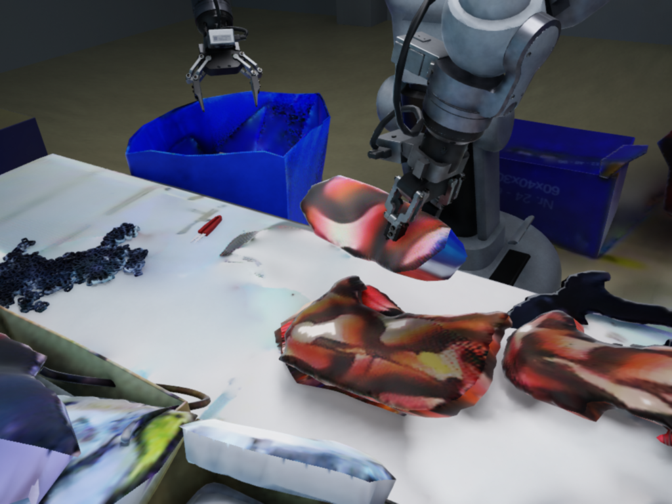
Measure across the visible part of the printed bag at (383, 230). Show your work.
True size ≈ 22.8 cm
Opposite edges: (307, 194), (459, 267)
Size in pixels = √((459 - 307)² + (267 - 194)²) = 169 px
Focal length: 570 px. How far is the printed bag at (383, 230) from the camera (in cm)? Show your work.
Distance from the camera = focal length · true size / size in pixels = 570 · 22.8 / 169 = 76.9 cm
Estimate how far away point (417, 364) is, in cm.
69.5
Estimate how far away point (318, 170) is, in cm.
157.8
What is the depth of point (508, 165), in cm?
190.5
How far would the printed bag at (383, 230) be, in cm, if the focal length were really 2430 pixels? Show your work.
Distance from the camera = focal length · true size / size in pixels = 2430 · 22.8 / 169 = 327.8 cm
